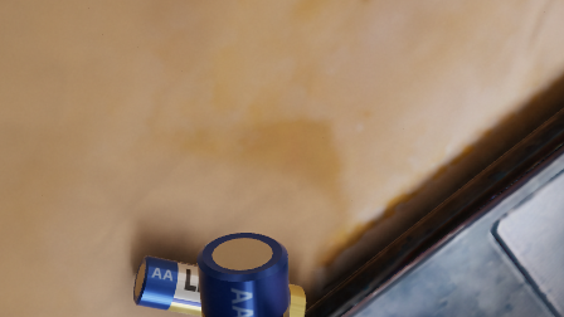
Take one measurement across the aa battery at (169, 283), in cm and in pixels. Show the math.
True size ≈ 1.4 cm
Edges: (165, 310), (174, 260)
Size in the image = √((174 − 165)² + (310 − 260)²) = 51 px
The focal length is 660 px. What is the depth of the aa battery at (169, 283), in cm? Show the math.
Depth = focal length × true size ÷ size in the image = 660 × 1.4 ÷ 51 = 18.1 cm
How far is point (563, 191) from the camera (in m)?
0.195
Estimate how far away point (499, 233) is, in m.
0.198
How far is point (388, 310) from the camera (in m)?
0.203
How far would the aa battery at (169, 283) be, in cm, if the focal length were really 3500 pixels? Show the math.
Depth = focal length × true size ÷ size in the image = 3500 × 1.4 ÷ 51 = 96.1 cm
